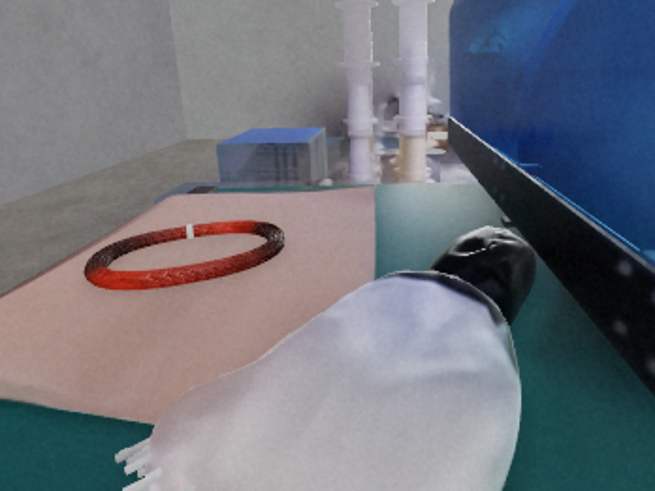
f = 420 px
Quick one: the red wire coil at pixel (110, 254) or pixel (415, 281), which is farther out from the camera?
red wire coil at pixel (110, 254)
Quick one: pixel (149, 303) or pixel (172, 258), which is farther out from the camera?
pixel (172, 258)
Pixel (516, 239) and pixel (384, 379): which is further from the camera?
pixel (516, 239)
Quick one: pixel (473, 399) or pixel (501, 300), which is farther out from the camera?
pixel (501, 300)
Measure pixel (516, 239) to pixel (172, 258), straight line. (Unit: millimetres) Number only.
264
